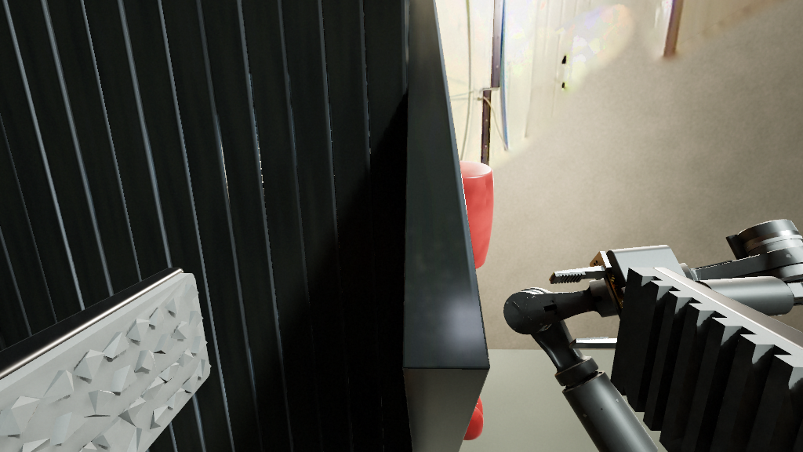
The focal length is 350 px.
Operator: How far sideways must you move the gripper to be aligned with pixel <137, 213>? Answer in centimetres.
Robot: 11.6 centimetres left, more or less.
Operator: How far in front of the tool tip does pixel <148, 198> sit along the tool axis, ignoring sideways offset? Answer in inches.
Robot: 3.2 inches more.
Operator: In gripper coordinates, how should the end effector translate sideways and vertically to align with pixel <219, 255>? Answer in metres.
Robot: Move 0.083 metres left and 0.014 metres down.
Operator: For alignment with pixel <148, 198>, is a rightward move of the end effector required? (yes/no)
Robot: No.
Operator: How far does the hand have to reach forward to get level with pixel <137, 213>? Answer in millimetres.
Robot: Pixel <137, 213>: 81 millimetres.
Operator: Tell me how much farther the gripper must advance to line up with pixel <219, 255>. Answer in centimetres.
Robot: 7.9 centimetres forward.
